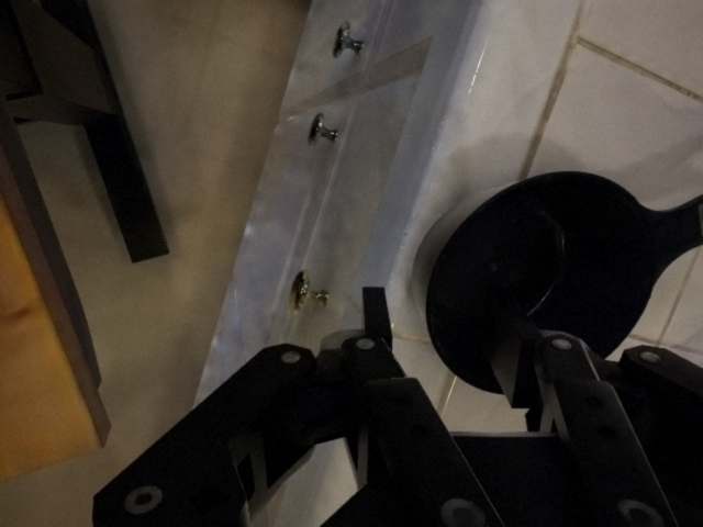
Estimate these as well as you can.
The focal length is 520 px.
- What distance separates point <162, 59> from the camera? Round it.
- Roughly 99 cm
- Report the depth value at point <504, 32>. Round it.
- Roughly 20 cm
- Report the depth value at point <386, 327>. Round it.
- Roughly 14 cm
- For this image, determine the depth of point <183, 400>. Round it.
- Roughly 115 cm
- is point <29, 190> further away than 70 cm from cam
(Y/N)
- N
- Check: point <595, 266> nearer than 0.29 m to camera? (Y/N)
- Y
